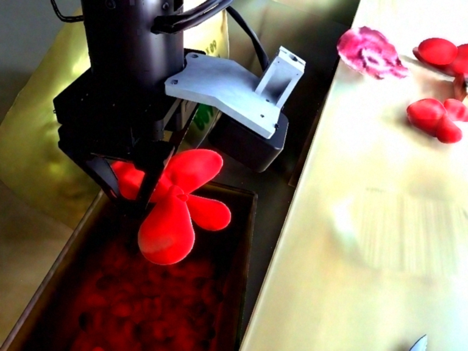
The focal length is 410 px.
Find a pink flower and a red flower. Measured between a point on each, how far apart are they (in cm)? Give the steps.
Pink flower: at (382, 55), depth: about 80.1 cm
Red flower: at (439, 126), depth: about 72.9 cm
Difference across the image: about 16.5 cm
Depth difference = 80.1 - 72.9 = 7.2 cm
Total distance = sqrt(difference across the image^2 + depth difference^2) = sqrt(16.5^2 + 7.2^2) = 18.0 cm
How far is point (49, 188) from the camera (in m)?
1.231
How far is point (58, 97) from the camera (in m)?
0.231
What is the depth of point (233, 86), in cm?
24.4
